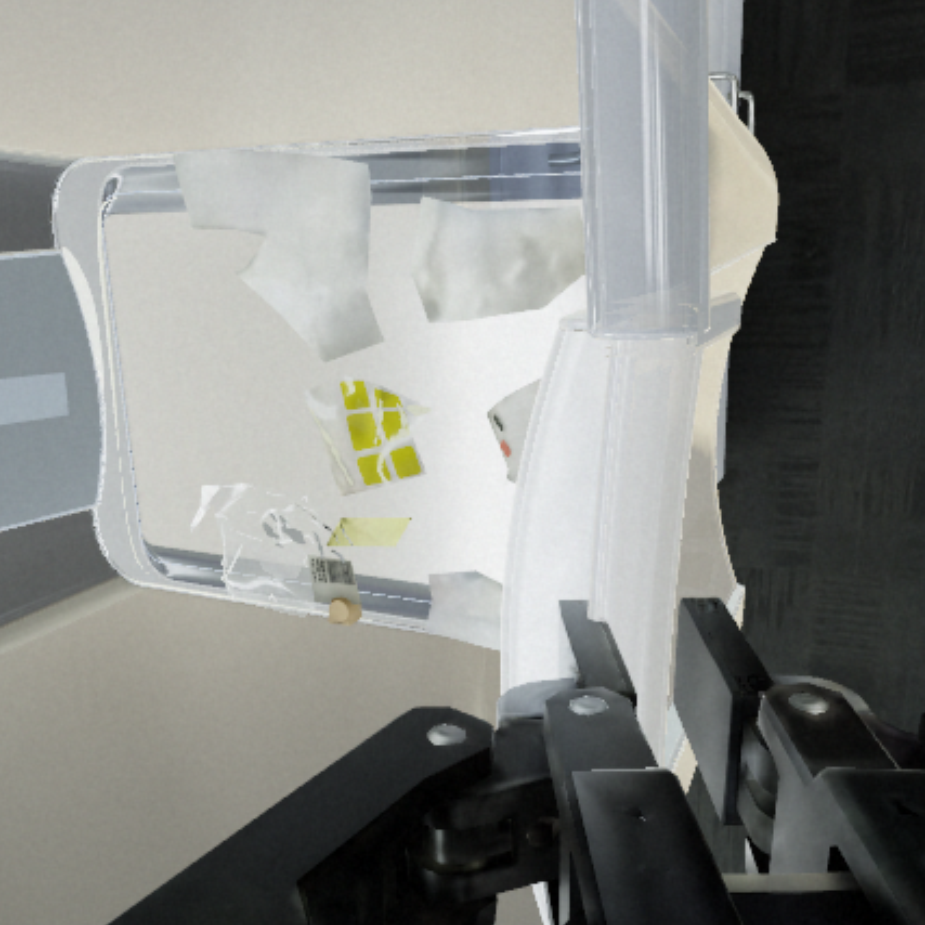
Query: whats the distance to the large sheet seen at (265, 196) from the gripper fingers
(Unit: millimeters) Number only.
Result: 369
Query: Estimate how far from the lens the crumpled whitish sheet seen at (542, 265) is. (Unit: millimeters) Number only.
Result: 412
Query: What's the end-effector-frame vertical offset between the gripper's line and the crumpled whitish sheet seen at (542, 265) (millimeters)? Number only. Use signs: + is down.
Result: -54
